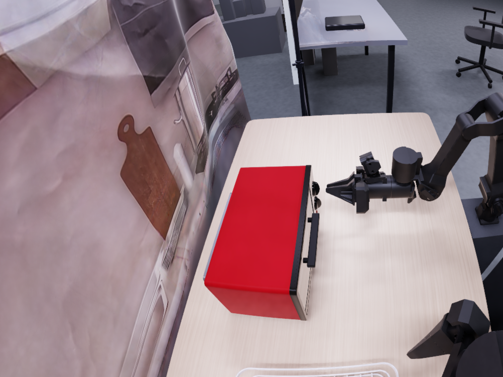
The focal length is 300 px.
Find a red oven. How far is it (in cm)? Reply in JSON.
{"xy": [264, 270], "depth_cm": 52.4}
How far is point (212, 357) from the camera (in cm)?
57.6
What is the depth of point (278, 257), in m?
0.540
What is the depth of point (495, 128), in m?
0.474
